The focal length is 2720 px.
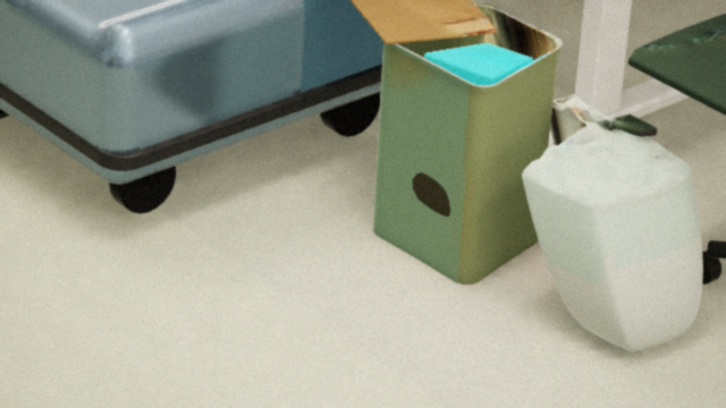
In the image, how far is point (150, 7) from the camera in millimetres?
4652

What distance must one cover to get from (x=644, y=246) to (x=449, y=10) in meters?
0.563

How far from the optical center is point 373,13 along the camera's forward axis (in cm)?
463.4

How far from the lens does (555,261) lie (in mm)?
4450

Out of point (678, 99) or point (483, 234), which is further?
point (678, 99)

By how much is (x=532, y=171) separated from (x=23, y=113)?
94.7cm

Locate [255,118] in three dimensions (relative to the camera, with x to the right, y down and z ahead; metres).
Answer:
(-0.188, -0.150, 4.772)

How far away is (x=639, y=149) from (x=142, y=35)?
2.784ft

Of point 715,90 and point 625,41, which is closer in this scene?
point 715,90

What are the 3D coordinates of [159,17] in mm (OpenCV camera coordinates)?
(-343, -314, 4584)

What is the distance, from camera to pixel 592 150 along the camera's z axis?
14.695 feet

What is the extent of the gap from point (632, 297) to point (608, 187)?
183mm

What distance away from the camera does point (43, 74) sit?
4.694m

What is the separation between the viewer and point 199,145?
15.440 ft

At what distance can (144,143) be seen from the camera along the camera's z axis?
4634 millimetres

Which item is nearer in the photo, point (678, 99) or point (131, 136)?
point (131, 136)

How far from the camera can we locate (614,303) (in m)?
4.402
